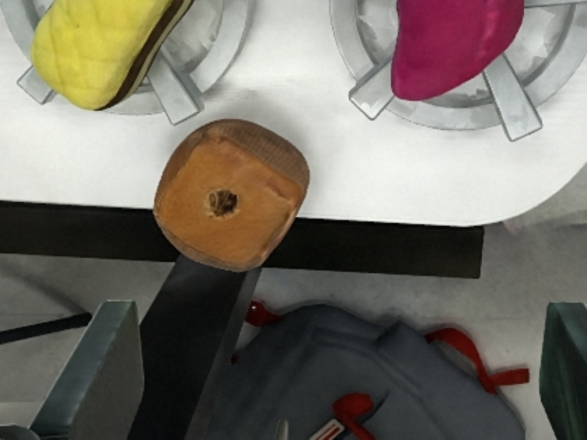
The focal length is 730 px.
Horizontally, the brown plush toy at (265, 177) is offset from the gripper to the left.
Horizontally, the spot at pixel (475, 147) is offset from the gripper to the right.
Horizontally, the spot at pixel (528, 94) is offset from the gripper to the right.
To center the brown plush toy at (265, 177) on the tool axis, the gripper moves 1.3 inches to the left and 1.7 inches down.
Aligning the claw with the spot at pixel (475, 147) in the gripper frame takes 3.0 inches to the right and 1.8 inches down.
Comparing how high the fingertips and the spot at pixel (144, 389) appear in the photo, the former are higher.
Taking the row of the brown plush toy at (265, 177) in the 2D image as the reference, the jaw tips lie below it.
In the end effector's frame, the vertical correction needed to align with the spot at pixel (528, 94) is 0.5 inches down.
